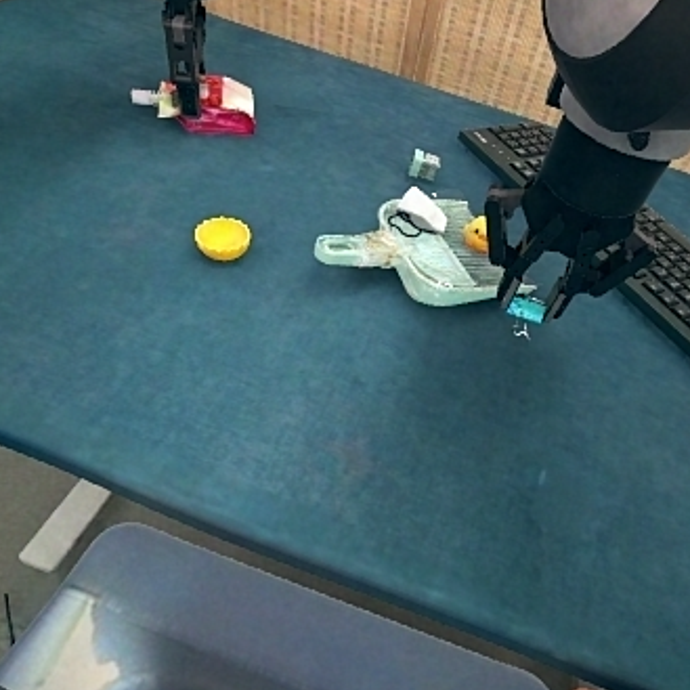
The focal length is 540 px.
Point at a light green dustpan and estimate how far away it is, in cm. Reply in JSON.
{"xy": [470, 277], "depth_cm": 49.3}
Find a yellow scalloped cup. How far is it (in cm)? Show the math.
Position in the image: (212, 244)
Edge pixels: (195, 239), (249, 239)
Apparent span = 249 - 195 = 54 px
True span: about 4.7 cm
Distance from the camera = focal length * true span / apparent span = 540 * 4.7 / 54 = 47.0 cm
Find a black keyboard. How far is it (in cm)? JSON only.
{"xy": [682, 269], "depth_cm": 58.5}
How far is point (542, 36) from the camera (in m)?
1.00
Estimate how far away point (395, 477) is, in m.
0.38
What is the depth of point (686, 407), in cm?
47.9
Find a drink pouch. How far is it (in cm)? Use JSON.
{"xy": [219, 97], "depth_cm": 61.5}
